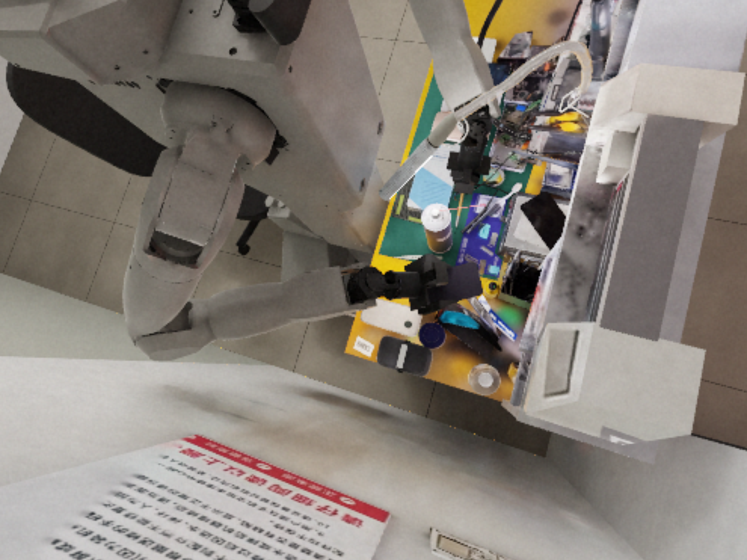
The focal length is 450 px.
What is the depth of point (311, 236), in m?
1.555
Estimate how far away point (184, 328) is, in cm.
92.5
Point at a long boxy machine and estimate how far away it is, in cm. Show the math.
Position in the image: (583, 340)
Edges: (604, 439), (670, 66)
Apparent size = sqrt((670 - 604)**2 + (439 - 66)**2) = 379 px
True size ~ 53.6 cm
Depth = focal length * true size / apparent size = 450 * 53.6 / 379 = 63.6 cm
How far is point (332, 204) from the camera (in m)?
0.920
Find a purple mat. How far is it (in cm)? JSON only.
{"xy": [467, 242], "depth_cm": 117.6}
